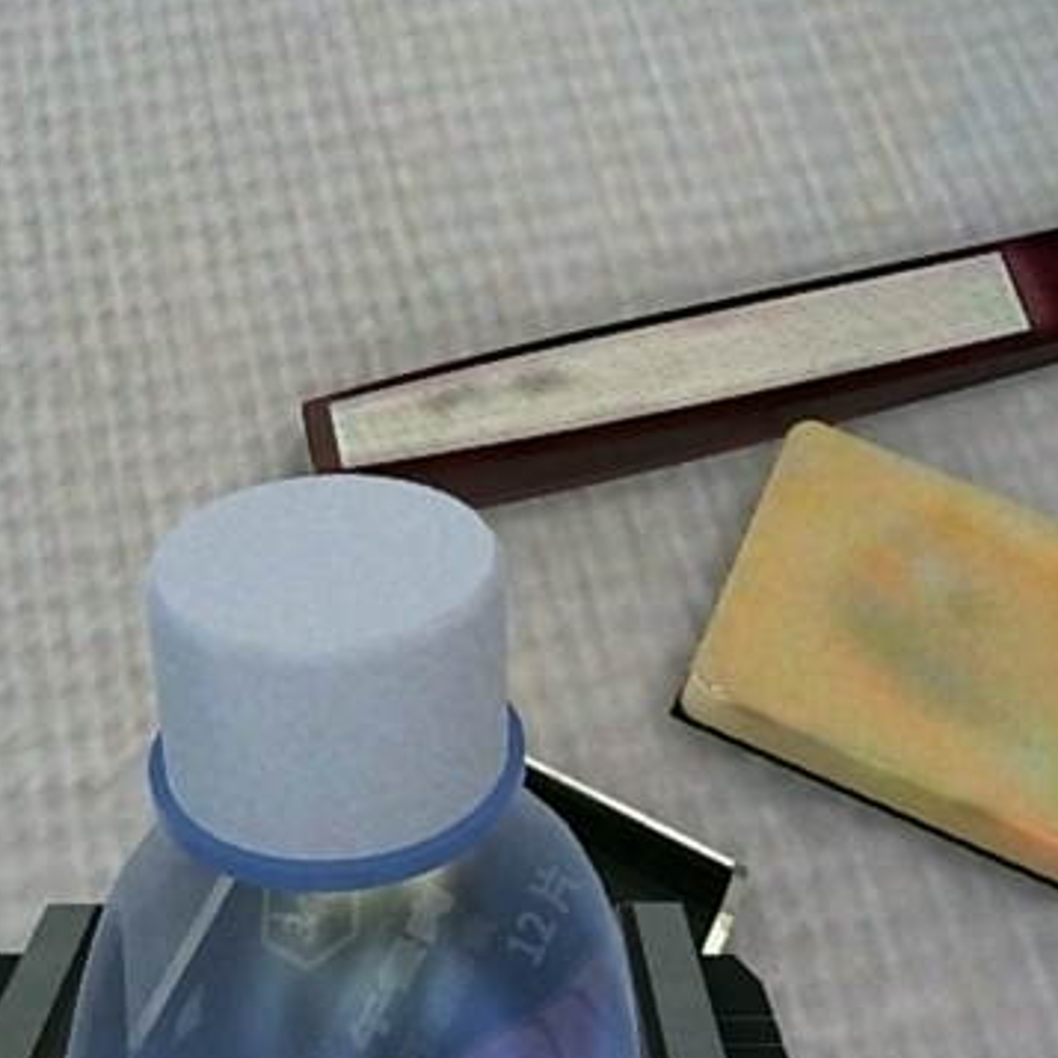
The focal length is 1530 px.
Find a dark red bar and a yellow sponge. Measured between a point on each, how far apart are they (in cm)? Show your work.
Dark red bar: pixel (475, 451), depth ≈ 36.5 cm
Yellow sponge: pixel (943, 629), depth ≈ 34.1 cm
Offset in the image plane ≈ 11.1 cm
Depth offset = 36.5 − 34.1 = 2.4 cm
Total distance = √(offset in the image plane² + depth offset²) = √(11.1² + 2.4²) = 11.4 cm
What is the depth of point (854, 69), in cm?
44.9
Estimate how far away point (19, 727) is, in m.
0.365
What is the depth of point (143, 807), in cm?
35.6
